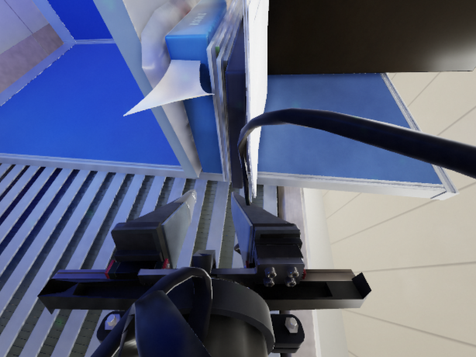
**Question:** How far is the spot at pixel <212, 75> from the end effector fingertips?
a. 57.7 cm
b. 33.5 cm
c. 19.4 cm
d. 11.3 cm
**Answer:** d.

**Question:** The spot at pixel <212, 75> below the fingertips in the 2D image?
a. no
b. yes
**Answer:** a.

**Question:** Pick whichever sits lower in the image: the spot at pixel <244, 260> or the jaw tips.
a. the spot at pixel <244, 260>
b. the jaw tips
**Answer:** a.

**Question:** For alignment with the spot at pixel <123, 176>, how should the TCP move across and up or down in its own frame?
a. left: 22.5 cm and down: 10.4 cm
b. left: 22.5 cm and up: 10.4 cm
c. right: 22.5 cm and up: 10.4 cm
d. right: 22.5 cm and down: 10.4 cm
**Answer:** a.

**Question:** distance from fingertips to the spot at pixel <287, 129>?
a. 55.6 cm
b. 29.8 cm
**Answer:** b.

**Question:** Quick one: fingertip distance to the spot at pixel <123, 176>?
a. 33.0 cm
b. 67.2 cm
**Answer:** a.

